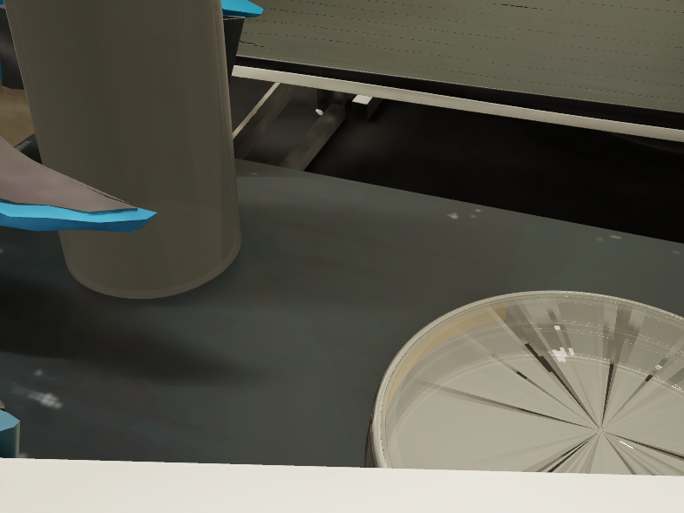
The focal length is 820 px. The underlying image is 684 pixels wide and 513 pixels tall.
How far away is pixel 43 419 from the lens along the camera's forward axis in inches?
7.65

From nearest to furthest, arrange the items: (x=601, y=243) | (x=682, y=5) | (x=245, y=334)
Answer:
(x=245, y=334) < (x=601, y=243) < (x=682, y=5)

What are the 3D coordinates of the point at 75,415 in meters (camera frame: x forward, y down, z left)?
(0.196, 0.038, 0.063)

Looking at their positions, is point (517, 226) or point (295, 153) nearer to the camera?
point (517, 226)

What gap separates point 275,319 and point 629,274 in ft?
0.346

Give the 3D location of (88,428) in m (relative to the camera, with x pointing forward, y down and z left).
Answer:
(0.192, 0.040, 0.059)

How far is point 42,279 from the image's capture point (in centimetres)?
23.8

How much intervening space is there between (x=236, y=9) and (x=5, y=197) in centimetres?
10.9

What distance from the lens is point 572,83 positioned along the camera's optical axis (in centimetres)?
34.4

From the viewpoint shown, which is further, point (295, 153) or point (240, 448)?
point (295, 153)

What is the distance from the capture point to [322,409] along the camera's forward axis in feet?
0.646

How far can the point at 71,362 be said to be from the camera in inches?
8.27

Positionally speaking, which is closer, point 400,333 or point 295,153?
point 400,333

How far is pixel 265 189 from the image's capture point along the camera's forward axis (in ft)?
0.917

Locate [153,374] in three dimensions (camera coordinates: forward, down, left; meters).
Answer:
(0.207, 0.030, 0.047)

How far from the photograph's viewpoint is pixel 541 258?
0.248 m

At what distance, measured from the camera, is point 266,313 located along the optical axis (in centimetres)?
22.6

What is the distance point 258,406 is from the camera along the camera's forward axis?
0.198 metres

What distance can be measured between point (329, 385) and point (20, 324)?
0.087 meters

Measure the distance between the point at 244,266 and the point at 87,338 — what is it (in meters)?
0.050

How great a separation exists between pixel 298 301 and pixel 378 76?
15.4 centimetres

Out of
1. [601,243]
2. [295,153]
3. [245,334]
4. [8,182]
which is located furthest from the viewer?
[295,153]

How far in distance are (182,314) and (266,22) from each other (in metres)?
0.220
